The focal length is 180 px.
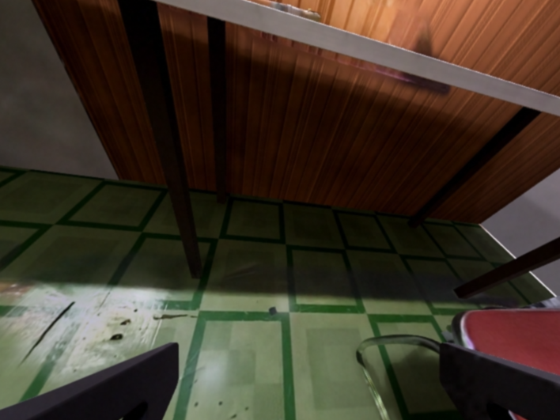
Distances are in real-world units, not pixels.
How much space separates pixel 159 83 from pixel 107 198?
0.843 meters

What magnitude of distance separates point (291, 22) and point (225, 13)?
0.065 m

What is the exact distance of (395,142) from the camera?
853 mm

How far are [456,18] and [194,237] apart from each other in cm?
104.3

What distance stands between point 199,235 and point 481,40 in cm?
123.6

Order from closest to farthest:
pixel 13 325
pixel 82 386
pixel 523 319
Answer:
pixel 82 386, pixel 523 319, pixel 13 325

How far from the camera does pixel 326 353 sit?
22.39 inches

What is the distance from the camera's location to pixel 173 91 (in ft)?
2.254

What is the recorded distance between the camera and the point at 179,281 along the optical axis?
2.105ft

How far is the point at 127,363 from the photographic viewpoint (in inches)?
1.78

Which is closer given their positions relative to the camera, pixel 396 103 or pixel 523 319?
pixel 523 319

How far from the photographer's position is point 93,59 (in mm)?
620

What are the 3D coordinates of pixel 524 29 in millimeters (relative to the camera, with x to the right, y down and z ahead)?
(800, -588, 600)

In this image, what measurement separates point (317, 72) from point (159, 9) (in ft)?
1.654

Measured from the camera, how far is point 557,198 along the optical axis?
3.214ft

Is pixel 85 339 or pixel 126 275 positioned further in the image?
pixel 126 275

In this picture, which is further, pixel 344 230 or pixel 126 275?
pixel 344 230

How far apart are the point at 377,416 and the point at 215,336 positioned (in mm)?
499

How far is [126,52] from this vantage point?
61.1cm

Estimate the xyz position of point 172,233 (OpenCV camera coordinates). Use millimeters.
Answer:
(-446, 102, 774)

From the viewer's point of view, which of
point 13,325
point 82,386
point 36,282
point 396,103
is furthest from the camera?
point 396,103

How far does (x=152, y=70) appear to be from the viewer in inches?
10.05

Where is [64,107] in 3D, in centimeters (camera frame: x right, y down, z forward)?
(-79.9, -37.9, 70.3)
